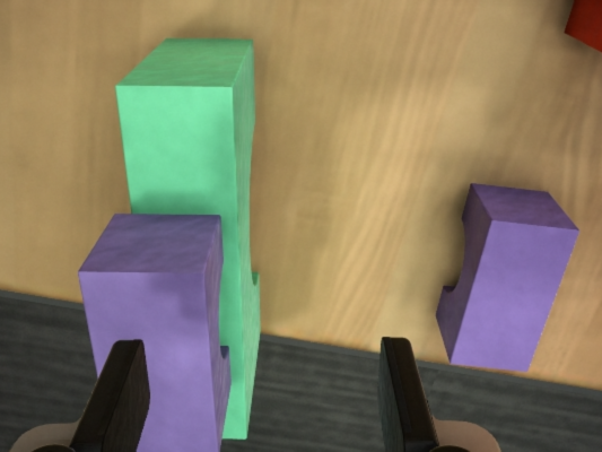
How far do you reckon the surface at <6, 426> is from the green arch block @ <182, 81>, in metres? 1.814 metres
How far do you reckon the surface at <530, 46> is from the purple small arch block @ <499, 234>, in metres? 0.078 metres
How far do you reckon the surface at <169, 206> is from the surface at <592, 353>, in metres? 0.242 metres
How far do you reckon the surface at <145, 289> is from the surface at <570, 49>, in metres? 0.196 metres
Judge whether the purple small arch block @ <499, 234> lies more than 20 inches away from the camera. Nope
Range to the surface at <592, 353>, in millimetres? 330 millimetres
